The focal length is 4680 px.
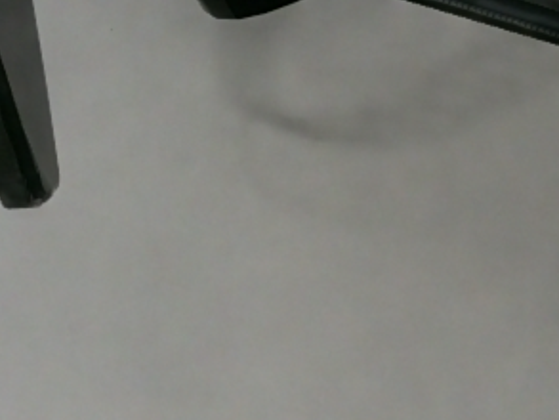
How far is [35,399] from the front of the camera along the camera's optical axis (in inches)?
33.15

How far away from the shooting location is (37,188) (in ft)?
1.905

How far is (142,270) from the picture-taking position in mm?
863

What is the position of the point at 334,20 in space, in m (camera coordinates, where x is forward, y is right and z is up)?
(0.906, 0.011, 0.037)

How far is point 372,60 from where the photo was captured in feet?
2.946

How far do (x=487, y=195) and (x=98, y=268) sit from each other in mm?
74

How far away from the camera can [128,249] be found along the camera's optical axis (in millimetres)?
866

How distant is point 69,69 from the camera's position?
0.899 meters

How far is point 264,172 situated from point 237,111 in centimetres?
1.7

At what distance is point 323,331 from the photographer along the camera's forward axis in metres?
0.851

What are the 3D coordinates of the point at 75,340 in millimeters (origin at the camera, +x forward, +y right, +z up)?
(851, -37, -24)

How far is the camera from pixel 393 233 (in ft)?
2.844

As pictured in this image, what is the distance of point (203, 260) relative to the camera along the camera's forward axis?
86.4cm

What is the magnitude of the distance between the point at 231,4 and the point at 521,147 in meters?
0.064

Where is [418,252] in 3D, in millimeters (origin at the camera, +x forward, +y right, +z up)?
(864, 26, -8)
